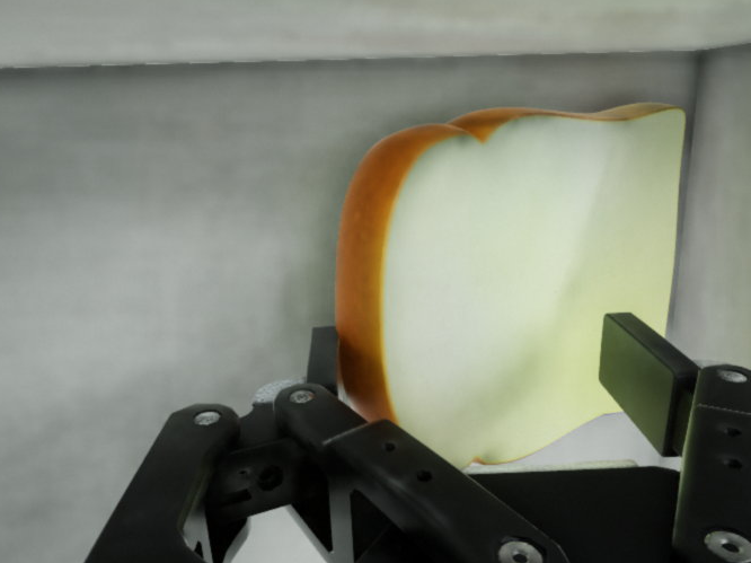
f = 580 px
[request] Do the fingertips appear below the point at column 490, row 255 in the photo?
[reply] Yes.
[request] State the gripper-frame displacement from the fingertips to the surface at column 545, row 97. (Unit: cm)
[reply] About 3.1 cm right, 6.7 cm up and 4.7 cm forward.
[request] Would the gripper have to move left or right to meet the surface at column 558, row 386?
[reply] I'm going with right.
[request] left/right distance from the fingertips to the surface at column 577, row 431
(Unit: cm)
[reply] I'd say 5.9 cm right.
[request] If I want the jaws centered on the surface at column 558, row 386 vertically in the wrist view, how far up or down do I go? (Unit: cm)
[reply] Looks like 1.9 cm down.
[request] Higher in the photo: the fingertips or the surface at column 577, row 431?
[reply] In the photo, the fingertips appear higher than the surface at column 577, row 431.
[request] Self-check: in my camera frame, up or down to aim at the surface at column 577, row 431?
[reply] The answer is down.
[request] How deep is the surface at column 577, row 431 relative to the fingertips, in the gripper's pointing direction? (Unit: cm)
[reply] About 4.8 cm, forward only.
